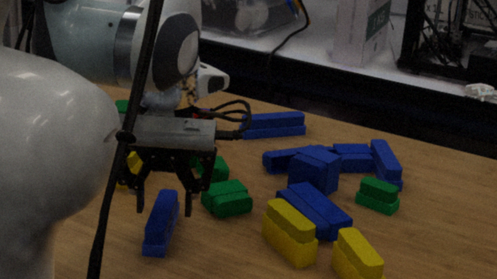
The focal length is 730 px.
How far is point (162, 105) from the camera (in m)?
0.915
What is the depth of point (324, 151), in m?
1.202
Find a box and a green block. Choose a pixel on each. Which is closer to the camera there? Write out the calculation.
Box: pixel (363, 16), depth ≈ 156.5 cm
Green block: pixel (228, 199), depth ≈ 110.6 cm
Comparison: 110.6 < 156.5
Answer: green block
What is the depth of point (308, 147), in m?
1.214
